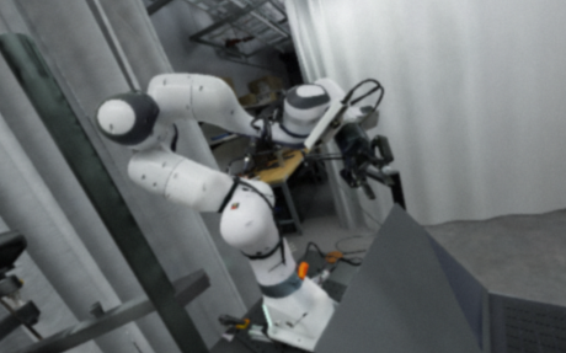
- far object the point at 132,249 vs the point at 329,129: the point at 329,129
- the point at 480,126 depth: 180.9 cm
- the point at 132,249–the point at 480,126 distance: 241.4 cm
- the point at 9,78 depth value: 69.6 cm
